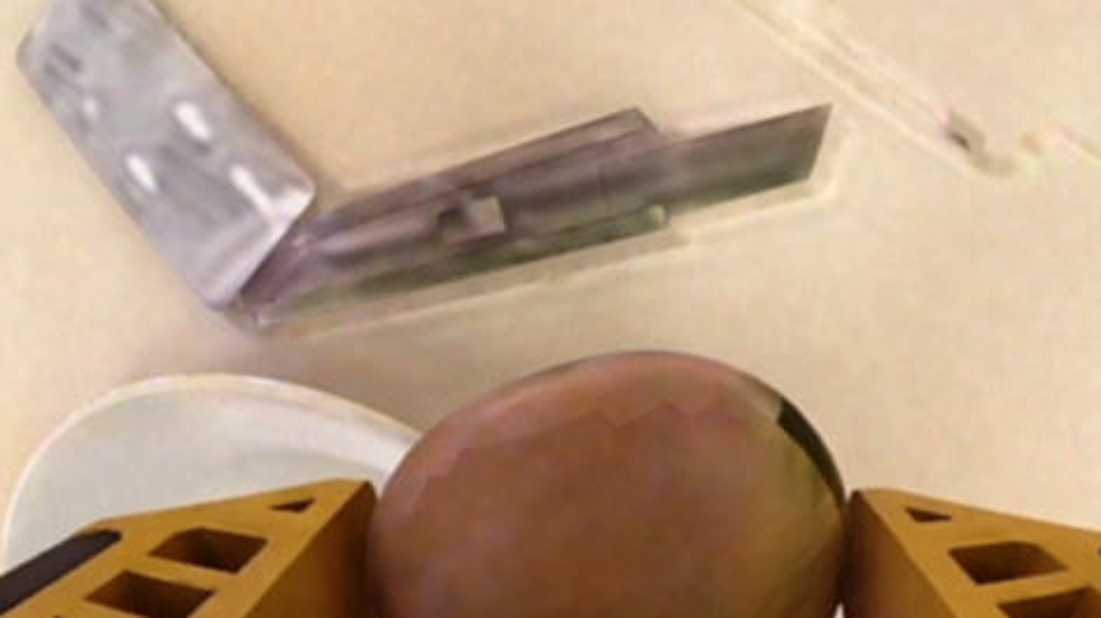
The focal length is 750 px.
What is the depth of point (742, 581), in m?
0.068
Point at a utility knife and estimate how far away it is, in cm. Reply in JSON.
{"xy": [626, 162], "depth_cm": 18.3}
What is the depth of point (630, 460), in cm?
7.0
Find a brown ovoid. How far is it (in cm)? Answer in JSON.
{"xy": [691, 584], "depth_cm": 6.7}
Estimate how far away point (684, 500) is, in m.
0.069
